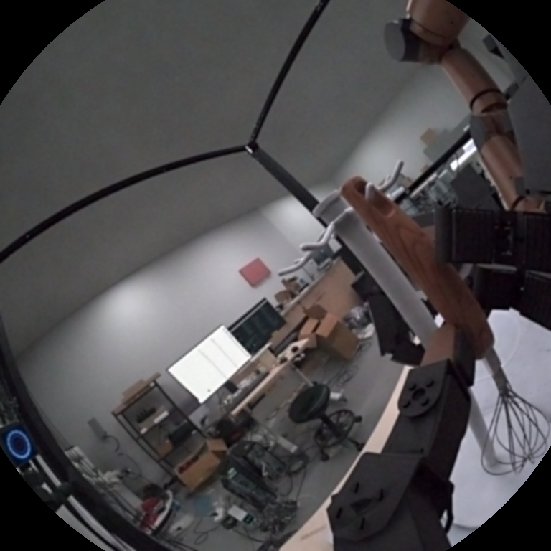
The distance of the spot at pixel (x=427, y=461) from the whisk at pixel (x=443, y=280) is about 77 mm.
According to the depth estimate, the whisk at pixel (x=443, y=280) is 84 mm from the camera.
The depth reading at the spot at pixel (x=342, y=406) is 1535 mm.
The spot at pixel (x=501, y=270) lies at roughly 75 mm from the camera.
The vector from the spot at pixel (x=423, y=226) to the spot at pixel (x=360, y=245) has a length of 94 mm.
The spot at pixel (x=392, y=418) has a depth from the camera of 418 mm.
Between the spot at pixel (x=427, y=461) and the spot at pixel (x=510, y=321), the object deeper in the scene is the spot at pixel (x=510, y=321).
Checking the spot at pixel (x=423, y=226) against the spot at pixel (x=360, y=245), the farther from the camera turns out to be the spot at pixel (x=423, y=226).
